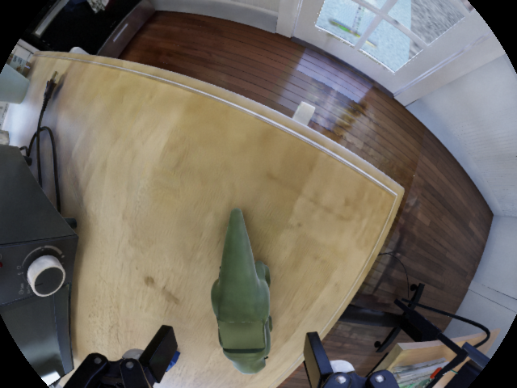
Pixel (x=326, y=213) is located 5 in from the end effector's fingertips.
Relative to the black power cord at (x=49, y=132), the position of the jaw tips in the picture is lower.
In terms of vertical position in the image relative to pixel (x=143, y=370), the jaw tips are further up.
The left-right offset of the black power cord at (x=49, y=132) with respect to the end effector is 10 in left.
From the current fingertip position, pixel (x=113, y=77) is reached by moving 6 in left, 9 in up and 2 in forward.
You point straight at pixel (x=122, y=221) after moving 5 in left and 3 in up.
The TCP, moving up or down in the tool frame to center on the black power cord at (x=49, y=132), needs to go 7 in up.
